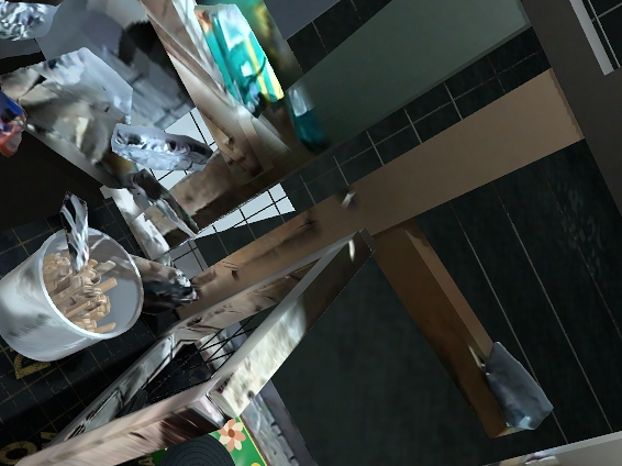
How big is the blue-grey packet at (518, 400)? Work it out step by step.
Physical span ~ 9.0 cm
Endpoints: (486, 361), (539, 425)
Span in the image = sqrt((539 - 486)**2 + (425 - 361)**2) = 83 px
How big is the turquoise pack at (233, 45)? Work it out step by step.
Physical span ~ 12.6 cm
Endpoints: (213, 5), (265, 109)
Span in the image = sqrt((265 - 213)**2 + (109 - 5)**2) = 116 px
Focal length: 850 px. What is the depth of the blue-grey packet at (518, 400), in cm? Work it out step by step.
Depth = focal length * physical span / span in the image = 850 * 9.0 / 83 = 92.2 cm
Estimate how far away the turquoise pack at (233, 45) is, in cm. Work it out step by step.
Depth = focal length * physical span / span in the image = 850 * 12.6 / 116 = 92.3 cm
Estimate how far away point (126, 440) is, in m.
0.79
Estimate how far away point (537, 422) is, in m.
0.92
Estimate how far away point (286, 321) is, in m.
0.80
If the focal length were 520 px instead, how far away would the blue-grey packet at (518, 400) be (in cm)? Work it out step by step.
Depth = focal length * physical span / span in the image = 520 * 9.0 / 83 = 56.4 cm
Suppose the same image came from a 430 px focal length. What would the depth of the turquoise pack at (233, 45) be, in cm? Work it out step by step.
Depth = focal length * physical span / span in the image = 430 * 12.6 / 116 = 46.7 cm
